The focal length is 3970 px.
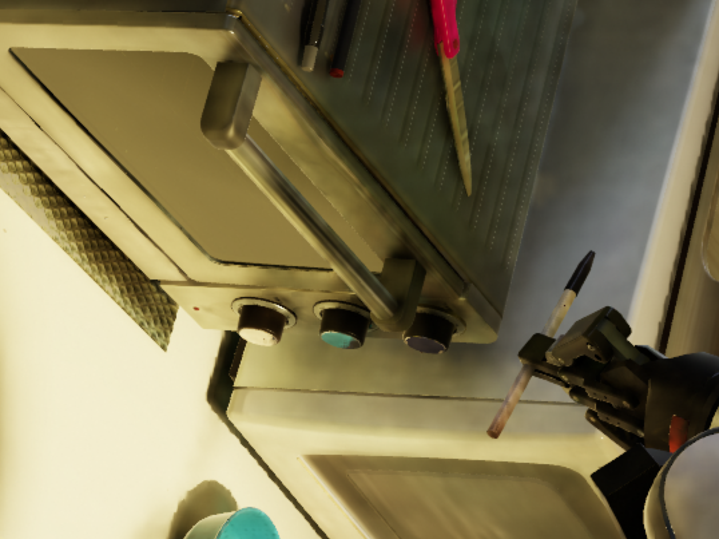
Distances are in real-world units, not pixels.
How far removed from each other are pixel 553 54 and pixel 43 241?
357 millimetres

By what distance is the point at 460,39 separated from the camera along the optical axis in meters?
2.467

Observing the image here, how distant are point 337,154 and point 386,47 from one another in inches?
3.43

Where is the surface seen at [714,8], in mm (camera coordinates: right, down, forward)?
(242, -178, 2712)

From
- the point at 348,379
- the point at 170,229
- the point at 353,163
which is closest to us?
the point at 353,163

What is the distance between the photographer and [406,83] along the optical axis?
2403mm

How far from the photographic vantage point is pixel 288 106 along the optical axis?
228.0 centimetres

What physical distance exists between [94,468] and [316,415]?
0.545ft

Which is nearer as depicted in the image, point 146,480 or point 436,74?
point 436,74

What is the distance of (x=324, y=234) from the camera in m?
2.342

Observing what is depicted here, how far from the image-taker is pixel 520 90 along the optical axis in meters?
2.549

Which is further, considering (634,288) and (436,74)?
(634,288)

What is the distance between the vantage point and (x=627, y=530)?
2284 mm

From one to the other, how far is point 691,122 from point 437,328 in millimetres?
275

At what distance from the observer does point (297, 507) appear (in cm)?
283.9

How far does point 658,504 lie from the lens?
7.093 ft

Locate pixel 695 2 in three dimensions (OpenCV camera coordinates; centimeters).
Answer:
(23.0, -18.3, 271.9)
